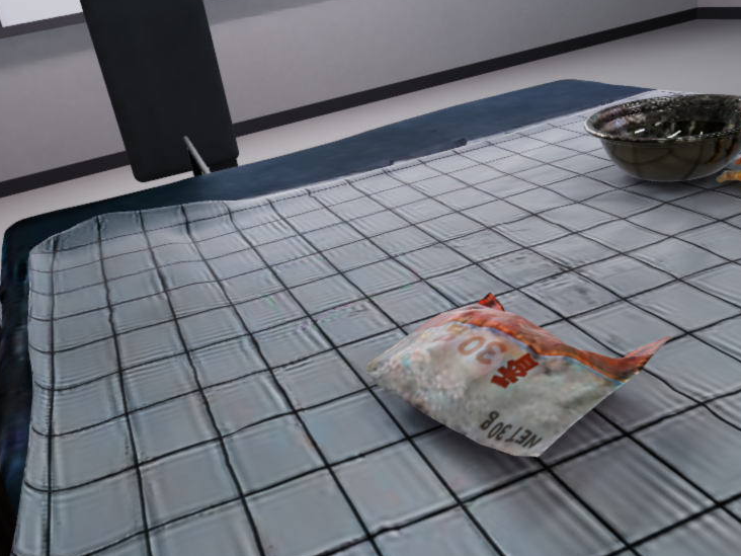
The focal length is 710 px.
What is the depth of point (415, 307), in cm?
42.3
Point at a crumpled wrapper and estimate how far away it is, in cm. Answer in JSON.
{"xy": [508, 372], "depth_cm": 29.4}
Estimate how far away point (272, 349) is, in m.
0.405
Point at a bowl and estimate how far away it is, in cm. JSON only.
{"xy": [653, 140], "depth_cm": 49.8}
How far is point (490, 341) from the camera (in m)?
0.310
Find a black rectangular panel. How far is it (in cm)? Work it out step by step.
Location: (174, 56)
Edges: (100, 65), (212, 39)
Size in the image = sqrt((212 - 100)^2 + (65 - 39)^2) = 115 px
Real size: about 21.8 cm
Distance from the camera = focal length * real size / size in the image = 710 * 21.8 / 115 = 134.6 cm
